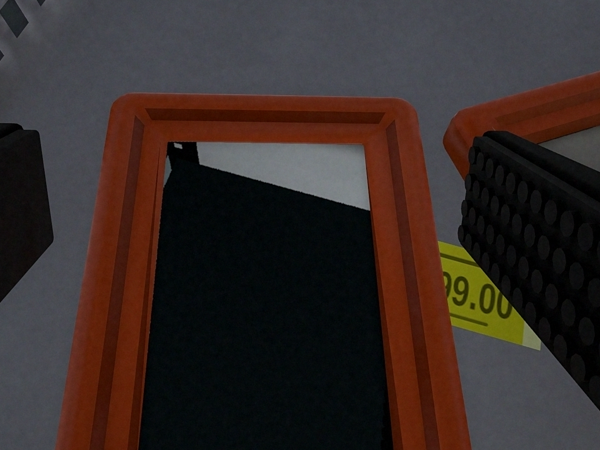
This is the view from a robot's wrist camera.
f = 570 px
Question: Give me the depth of the surface at (512, 256).
Answer: 81 mm.

Question: When you look at this picture and think about how far things are from the camera, which would you say is nearer, the surface at (218, 378) or the surface at (103, 141)?
Answer: The surface at (218, 378).

Question: Compare the surface at (95, 367) with the surface at (594, 291): which one is closer to the camera?
Answer: The surface at (594, 291).

Question: Checking: how far is the surface at (103, 141) from the surface at (1, 283)?
Answer: 70 mm.

Question: If I'm looking through this camera, how far away is the surface at (588, 250)?
Answer: 63 mm.

